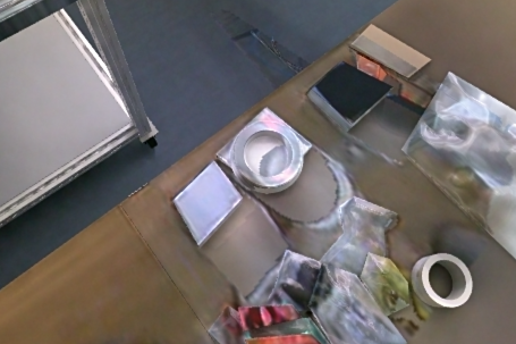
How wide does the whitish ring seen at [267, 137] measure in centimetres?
12.5
